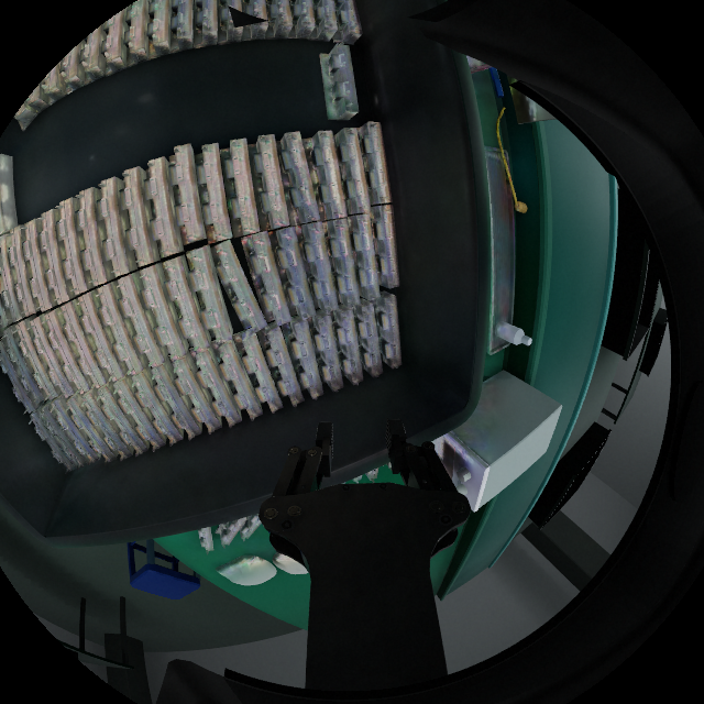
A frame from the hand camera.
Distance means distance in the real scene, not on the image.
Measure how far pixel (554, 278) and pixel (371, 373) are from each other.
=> 40.9 cm
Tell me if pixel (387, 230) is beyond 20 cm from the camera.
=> Yes
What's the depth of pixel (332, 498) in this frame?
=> 11.0 cm
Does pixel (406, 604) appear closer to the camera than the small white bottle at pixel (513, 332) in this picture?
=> Yes
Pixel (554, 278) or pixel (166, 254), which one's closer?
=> Pixel (166, 254)
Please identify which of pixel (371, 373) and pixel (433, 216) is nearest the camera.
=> Pixel (433, 216)
